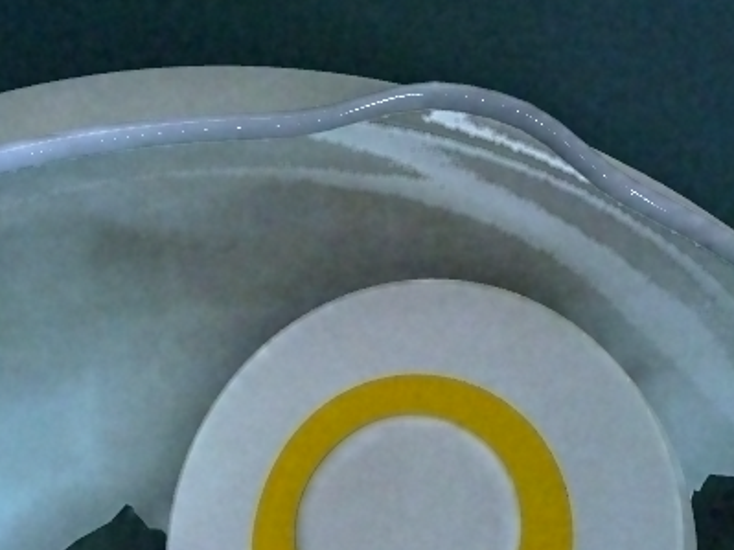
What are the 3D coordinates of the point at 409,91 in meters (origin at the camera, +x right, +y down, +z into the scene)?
(0.002, -0.011, 0.094)

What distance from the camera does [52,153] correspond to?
0.091 meters

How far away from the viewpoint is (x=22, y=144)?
0.297 ft

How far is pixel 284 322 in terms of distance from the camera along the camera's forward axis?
0.427ft

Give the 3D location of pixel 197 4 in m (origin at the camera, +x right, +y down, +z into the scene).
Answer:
(-0.013, -0.022, 0.131)

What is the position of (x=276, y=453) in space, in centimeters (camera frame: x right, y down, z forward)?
(-0.6, 1.3, 11.7)

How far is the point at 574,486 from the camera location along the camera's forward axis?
109 mm

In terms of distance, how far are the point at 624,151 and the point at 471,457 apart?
0.117 feet

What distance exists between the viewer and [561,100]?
0.133m

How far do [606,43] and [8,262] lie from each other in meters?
0.050

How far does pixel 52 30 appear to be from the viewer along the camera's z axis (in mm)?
132

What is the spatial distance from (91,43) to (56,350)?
2.5 centimetres

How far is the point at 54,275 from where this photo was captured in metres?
0.125

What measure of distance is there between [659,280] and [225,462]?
0.114ft

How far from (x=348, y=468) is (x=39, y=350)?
0.029 meters

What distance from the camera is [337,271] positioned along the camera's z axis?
0.128 metres

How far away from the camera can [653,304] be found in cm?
12.5
